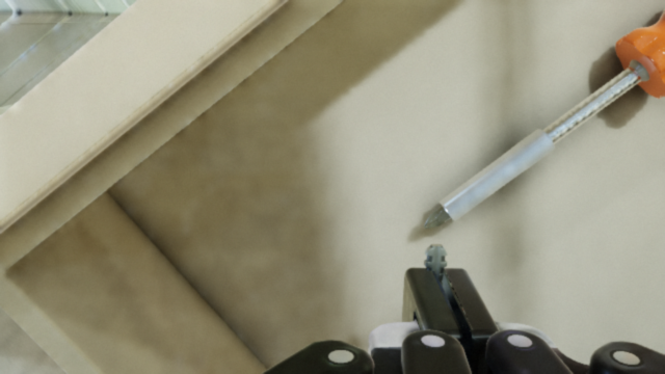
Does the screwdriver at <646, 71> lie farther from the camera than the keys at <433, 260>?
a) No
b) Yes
b) Yes

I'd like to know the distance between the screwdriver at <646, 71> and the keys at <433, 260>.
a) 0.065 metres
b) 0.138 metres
b) 0.138 metres

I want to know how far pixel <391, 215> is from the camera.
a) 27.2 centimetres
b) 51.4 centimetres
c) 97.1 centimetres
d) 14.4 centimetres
a) 27.2 centimetres

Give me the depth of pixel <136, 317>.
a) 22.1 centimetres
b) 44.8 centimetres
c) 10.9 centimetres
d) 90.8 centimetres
a) 22.1 centimetres

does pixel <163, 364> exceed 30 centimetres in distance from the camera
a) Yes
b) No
b) No

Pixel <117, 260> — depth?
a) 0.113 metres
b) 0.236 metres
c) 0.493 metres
b) 0.236 metres

